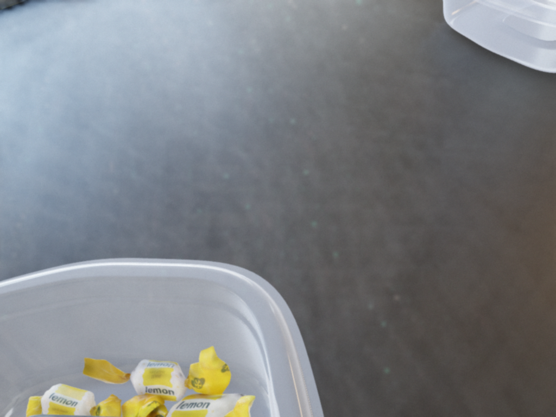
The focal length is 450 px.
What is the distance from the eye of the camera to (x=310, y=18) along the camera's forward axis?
42.7 centimetres

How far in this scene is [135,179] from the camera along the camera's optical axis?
1.012 ft

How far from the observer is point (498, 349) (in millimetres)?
202

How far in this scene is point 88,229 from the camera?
11.17 inches

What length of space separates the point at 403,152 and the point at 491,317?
0.120 m

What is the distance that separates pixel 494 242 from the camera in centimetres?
23.9

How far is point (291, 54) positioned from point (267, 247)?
0.205 m

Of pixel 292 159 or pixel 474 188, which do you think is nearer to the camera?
pixel 474 188

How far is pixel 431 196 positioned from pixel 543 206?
59 millimetres

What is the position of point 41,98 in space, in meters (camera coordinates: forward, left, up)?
(0.395, 0.206, 0.096)

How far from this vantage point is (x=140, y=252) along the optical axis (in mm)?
266

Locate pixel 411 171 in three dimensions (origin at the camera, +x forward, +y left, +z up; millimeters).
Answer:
(280, -82, 23)

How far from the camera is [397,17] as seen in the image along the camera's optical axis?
40.8 cm

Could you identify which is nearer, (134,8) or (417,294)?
(417,294)

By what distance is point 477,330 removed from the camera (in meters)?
0.209

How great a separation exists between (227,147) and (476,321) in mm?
193

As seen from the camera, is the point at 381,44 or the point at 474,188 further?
the point at 381,44
